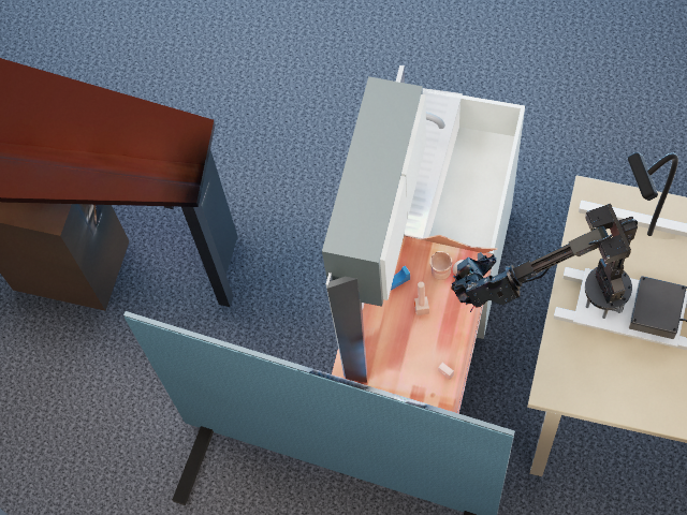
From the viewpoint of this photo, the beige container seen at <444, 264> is 2.9m away.
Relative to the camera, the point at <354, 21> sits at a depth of 3.8m.
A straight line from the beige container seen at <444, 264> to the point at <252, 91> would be 1.1m long.
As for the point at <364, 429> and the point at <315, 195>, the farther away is the point at <315, 195>.
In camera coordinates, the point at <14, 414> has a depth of 3.4m.
